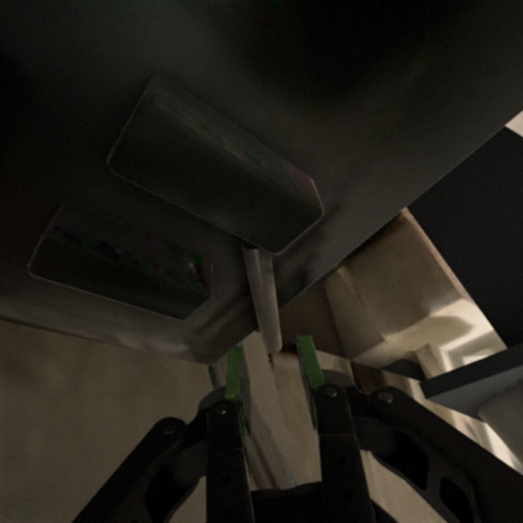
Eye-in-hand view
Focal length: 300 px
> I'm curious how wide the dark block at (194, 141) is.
about 3.7 centimetres
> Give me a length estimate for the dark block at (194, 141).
about 7.3 centimetres
